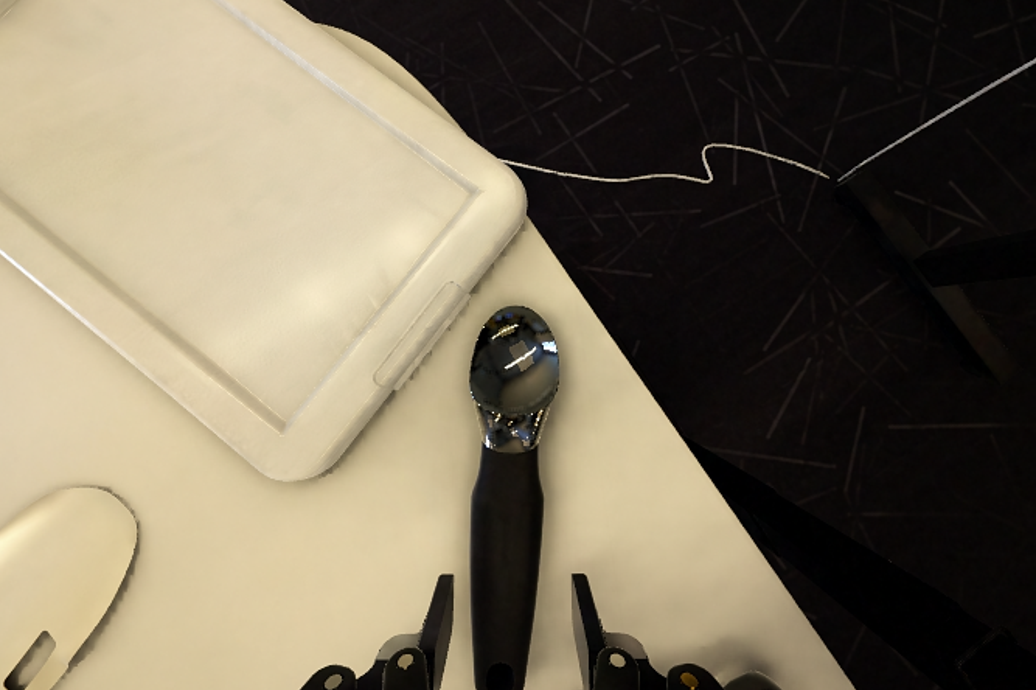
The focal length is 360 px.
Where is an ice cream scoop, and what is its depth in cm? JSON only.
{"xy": [510, 519], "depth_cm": 16.3}
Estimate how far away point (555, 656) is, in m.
0.18
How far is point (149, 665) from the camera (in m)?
0.18
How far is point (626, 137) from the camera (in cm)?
100.8
